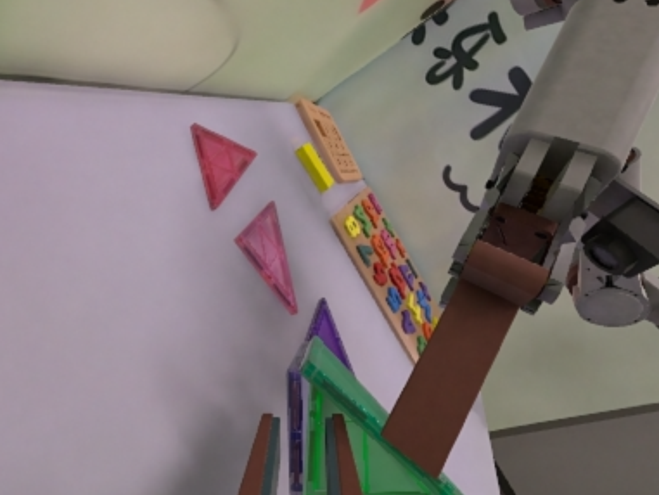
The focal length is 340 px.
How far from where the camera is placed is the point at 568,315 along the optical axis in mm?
626

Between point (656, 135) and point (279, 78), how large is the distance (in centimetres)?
52.7

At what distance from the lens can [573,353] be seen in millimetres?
662

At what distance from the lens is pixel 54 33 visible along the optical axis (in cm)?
14.0

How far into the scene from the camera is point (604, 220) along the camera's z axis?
145mm

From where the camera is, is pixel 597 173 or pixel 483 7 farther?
pixel 483 7

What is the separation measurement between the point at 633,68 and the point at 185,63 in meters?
0.24

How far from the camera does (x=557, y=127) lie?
0.425ft

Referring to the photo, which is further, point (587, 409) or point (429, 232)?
point (587, 409)

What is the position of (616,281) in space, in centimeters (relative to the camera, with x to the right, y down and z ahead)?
(29.9, 2.9, 38.6)

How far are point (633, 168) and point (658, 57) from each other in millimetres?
212

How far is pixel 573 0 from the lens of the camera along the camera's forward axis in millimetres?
239

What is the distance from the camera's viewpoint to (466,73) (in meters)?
0.51

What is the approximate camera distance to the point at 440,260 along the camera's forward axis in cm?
64.5

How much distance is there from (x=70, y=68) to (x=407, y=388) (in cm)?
22.5

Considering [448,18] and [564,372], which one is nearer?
[448,18]

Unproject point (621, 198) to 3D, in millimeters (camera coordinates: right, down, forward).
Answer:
(122, -23, 151)
